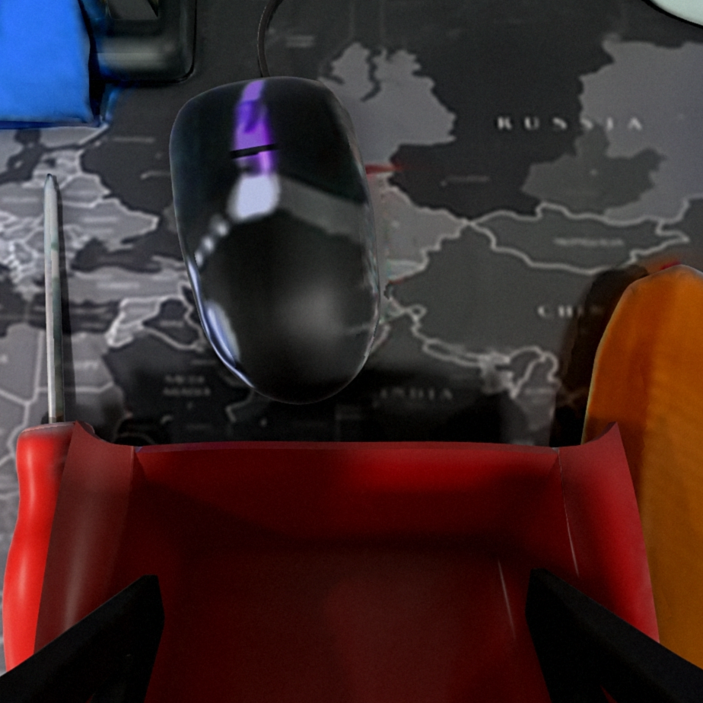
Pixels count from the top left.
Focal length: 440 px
Q: In this picture, how far from the camera is the black computer mouse at (306,319) in millimeters?
A: about 128 mm
Q: Compare the depth of the surface at (258,669) and the surface at (154,337). Which is farther?
A: the surface at (154,337)
Q: In terms of depth, which comes first from the camera: the surface at (240,93) or the surface at (463,470)?
A: the surface at (463,470)
Q: Does the surface at (465,673) appear deeper in the image than the surface at (173,76)?
A: no
Q: What is the distance between the surface at (258,669) and the black computer mouse at (306,319), measured point to point in millimeters?
A: about 89 mm
Q: Any idea how far the surface at (463,470) is from the surface at (112,504) in millimeters?
A: about 77 mm
Q: So how far away from us is the surface at (112,504) in this picture in millimeters?
A: about 95 mm
Q: dist the surface at (154,337) to the surface at (240,93) in millimeters?
A: about 91 mm
